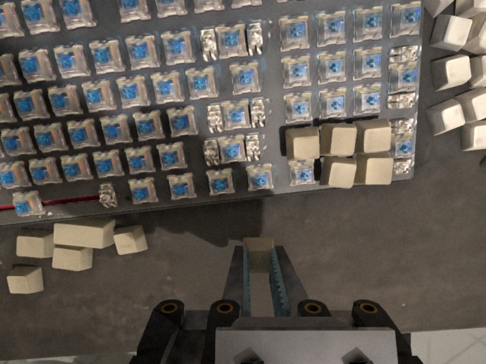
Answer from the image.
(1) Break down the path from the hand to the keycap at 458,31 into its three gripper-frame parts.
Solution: 117 millimetres to the right; 135 millimetres up; 29 millimetres forward
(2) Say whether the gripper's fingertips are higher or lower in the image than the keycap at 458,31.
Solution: lower
